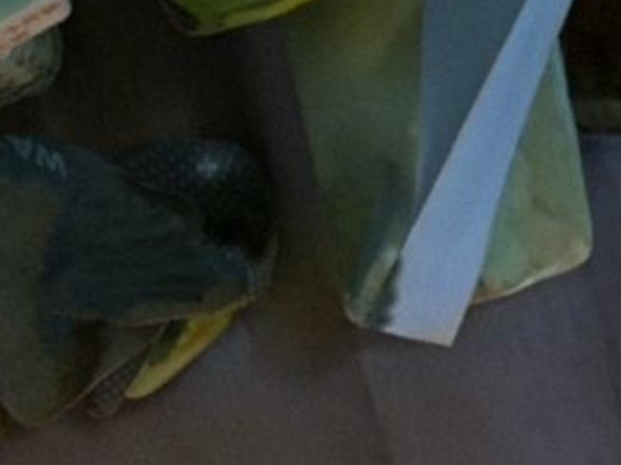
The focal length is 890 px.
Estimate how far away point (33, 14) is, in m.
0.21
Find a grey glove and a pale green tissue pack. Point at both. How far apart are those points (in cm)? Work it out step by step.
Grey glove: pixel (18, 248), depth ~ 30.0 cm
Pale green tissue pack: pixel (404, 110), depth ~ 30.0 cm
Difference in the image plane ~ 13.8 cm
Depth difference = 30.0 - 30.0 = 0.0 cm
Straight-line distance = sqrt(difference in the image plane**2 + depth difference**2) = sqrt(13.8**2 + 0.0**2) = 13.8 cm
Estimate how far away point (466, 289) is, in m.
0.30
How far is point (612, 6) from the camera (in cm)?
32.6
